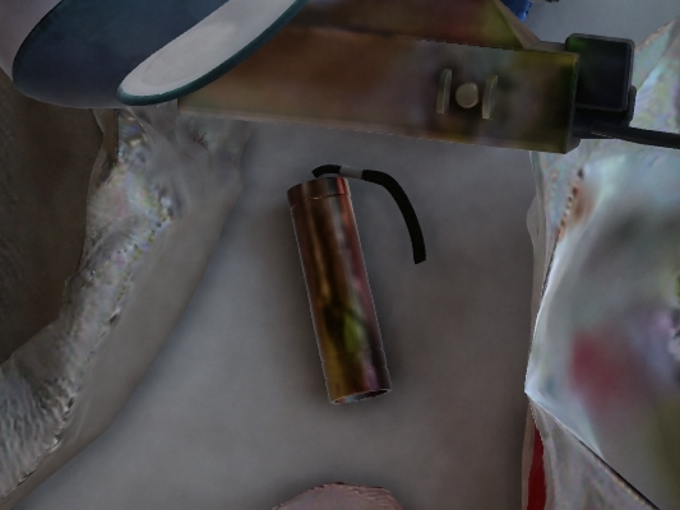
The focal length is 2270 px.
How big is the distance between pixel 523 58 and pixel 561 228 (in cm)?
9.7

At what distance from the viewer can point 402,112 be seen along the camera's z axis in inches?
29.80

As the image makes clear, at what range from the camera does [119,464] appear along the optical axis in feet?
3.081

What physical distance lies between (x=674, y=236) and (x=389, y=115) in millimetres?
192

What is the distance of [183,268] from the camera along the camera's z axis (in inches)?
36.18

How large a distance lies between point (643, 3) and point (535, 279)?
0.147 m

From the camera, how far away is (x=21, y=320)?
0.936 meters

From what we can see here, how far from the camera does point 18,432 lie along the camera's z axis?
0.895 meters

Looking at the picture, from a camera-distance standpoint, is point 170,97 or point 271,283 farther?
point 271,283

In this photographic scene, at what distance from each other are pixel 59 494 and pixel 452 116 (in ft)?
0.931

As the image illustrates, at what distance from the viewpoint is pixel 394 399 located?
92.5 cm

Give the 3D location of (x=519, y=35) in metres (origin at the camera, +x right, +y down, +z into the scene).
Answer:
(0.059, -0.073, 0.749)

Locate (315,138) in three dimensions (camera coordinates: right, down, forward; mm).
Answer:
(-10, -49, 946)

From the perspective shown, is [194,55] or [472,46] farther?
[472,46]

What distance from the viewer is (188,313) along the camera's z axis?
0.944 m

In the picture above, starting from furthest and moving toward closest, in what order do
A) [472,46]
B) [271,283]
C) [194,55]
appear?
[271,283] > [472,46] > [194,55]

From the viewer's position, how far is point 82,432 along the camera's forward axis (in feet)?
3.008
